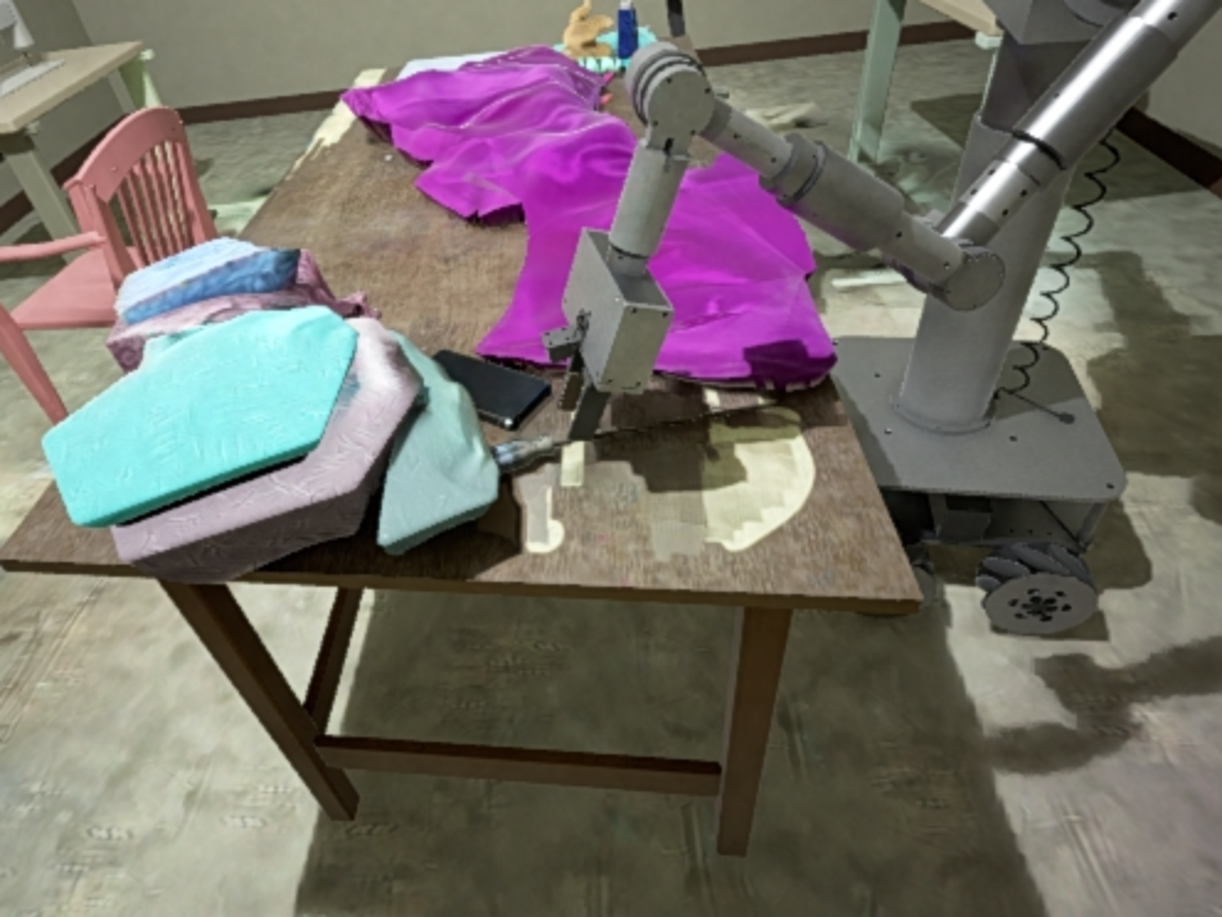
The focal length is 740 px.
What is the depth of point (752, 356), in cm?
79.7
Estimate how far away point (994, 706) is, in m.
1.334
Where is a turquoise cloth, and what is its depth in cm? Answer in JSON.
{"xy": [235, 378], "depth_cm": 64.3}
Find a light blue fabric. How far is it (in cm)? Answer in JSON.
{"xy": [200, 274], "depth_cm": 77.0}
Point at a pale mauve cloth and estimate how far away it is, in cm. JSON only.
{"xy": [252, 511], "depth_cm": 59.6}
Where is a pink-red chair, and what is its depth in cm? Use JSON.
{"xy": [104, 171], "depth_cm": 165.4}
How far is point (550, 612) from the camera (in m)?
1.594
